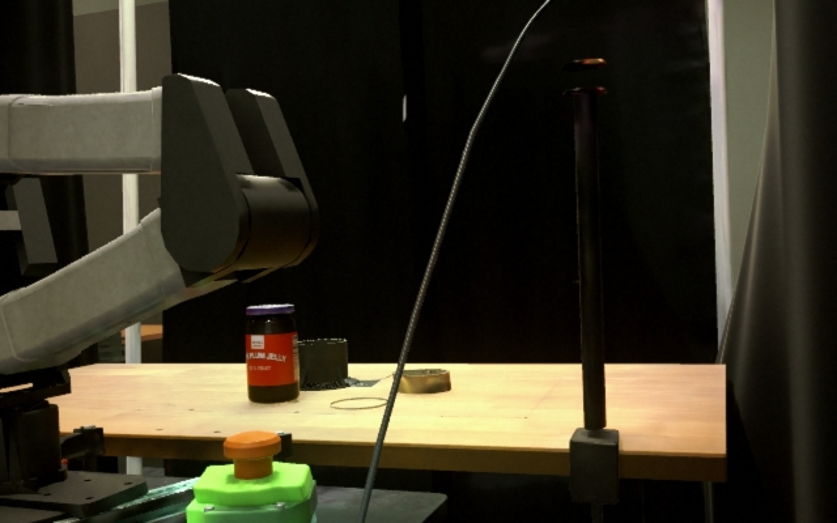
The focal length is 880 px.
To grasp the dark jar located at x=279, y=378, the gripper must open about 7 cm.
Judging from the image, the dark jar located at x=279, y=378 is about 12 cm long.
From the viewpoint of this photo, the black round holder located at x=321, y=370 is 131 cm away.
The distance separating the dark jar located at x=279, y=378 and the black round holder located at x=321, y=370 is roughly 13 cm.
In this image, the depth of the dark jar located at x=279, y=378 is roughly 119 cm.
